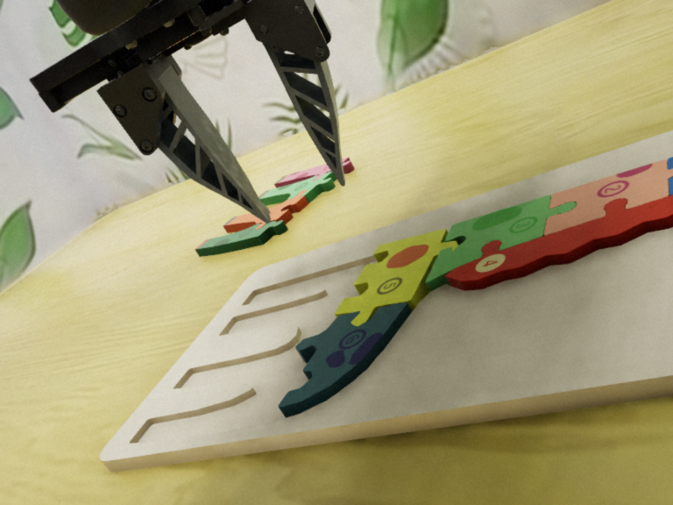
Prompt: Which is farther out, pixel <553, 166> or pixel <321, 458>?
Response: pixel <553, 166>

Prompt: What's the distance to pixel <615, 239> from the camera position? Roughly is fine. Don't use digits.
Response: twenty centimetres

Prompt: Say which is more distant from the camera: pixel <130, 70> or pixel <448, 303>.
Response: pixel <130, 70>

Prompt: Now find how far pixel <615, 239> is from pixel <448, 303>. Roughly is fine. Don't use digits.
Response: five centimetres

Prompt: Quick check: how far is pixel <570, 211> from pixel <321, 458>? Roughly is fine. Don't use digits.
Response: eleven centimetres

